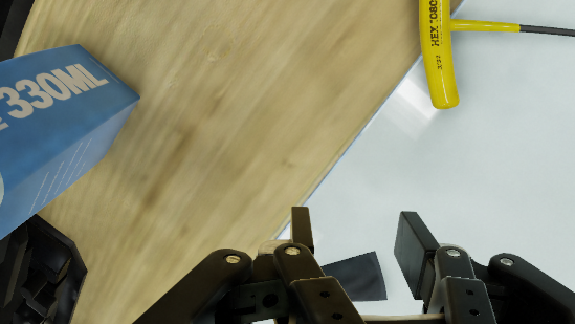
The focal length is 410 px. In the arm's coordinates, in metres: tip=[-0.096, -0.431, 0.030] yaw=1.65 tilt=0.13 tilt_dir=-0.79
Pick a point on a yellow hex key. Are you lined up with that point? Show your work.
Yellow hex key: pixel (438, 27)
Going straight down, the gripper lands at: (350, 182)
Offset right in the image ≈ 0.032 m
Offset up in the image ≈ 0.086 m
Image right, in the arm's axes = (cos(yaw), sin(yaw)) = (cos(1.65), sin(1.65)) = (-0.079, 0.997)
Image up, in the arm's axes = (-sin(yaw), cos(yaw)) = (-0.997, -0.079)
Move = offset right * image right + offset up * image up = 0.032 * (-0.079, 0.997) + 0.086 * (-0.997, -0.079) = (-0.088, 0.025) m
New position = tip + move = (-0.096, -0.431) + (-0.088, 0.025) = (-0.184, -0.406) m
Distance to move = sqrt((-0.088)^2 + 0.025^2) = 0.091 m
Lined up (within 0.02 m)? 0.091 >= 0.02, so no
